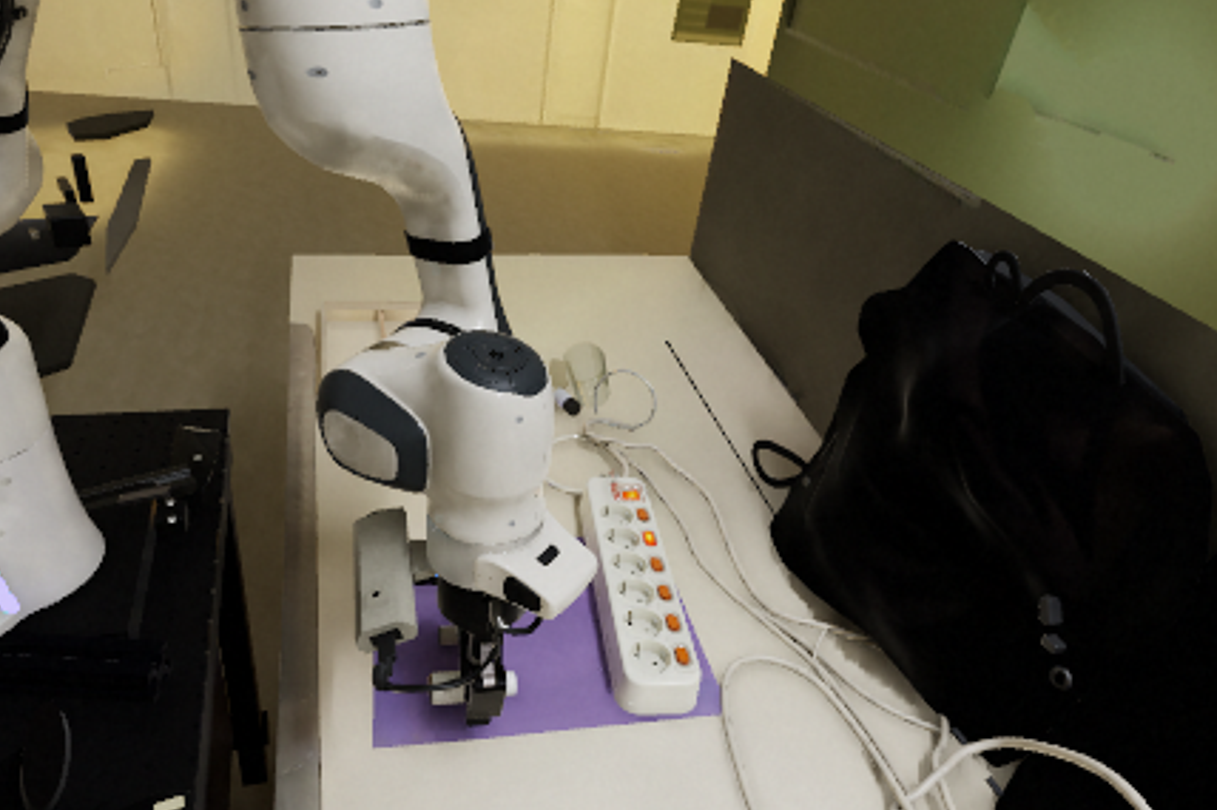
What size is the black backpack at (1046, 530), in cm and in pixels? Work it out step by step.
Physical span ~ 41.4 cm
Edge pixels: (861, 342), (1156, 641)
Span in the image = sqrt((1156 - 861)**2 + (641 - 342)**2) = 420 px
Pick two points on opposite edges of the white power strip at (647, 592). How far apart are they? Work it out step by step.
Physical span ~ 8.3 cm
Edge pixels: (597, 602), (676, 587)
Span in the image = sqrt((676 - 597)**2 + (602 - 587)**2) = 80 px
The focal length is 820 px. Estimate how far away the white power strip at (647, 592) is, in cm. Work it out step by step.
Depth = focal length * physical span / span in the image = 820 * 8.3 / 80 = 85.1 cm
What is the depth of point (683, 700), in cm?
75.5
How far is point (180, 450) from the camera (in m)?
0.914
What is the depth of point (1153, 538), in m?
0.615
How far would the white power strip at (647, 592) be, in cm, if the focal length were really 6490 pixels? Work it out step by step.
Depth = focal length * physical span / span in the image = 6490 * 8.3 / 80 = 673.3 cm
